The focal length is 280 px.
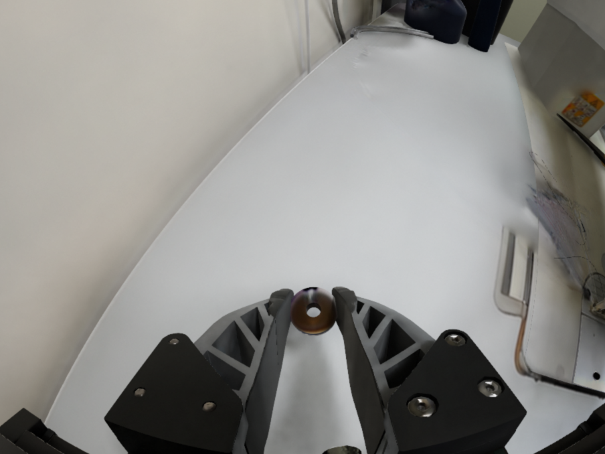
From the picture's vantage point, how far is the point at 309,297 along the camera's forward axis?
11.6 cm

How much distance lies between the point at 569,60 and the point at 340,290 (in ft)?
1.277

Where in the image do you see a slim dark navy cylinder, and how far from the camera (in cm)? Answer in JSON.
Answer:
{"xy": [483, 21], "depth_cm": 28.2}

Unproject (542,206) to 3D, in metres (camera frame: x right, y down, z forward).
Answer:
(0.206, -0.015, 0.173)

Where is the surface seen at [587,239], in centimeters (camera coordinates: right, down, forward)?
(25.6, 1.5, 15.3)

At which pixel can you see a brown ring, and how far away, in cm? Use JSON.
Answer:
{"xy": [314, 295], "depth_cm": 11.6}

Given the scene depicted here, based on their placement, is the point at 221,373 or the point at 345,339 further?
the point at 345,339

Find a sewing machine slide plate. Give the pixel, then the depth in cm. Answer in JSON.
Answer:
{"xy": [591, 329], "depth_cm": 11.7}

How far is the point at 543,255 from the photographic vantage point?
0.500 feet

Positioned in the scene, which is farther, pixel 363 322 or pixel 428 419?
pixel 363 322

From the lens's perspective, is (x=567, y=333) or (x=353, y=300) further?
(x=567, y=333)

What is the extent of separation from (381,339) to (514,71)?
474 mm

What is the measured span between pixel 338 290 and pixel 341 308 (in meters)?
0.010

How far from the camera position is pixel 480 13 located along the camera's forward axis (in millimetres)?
277

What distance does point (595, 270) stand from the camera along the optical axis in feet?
0.455

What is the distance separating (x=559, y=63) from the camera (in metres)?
0.197

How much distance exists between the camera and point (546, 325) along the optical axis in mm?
127

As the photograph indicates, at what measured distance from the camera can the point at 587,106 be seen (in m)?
0.187

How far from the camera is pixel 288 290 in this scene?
115 mm

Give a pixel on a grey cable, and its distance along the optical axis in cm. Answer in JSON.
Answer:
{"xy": [338, 24], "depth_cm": 29.3}

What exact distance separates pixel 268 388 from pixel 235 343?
0.067 ft
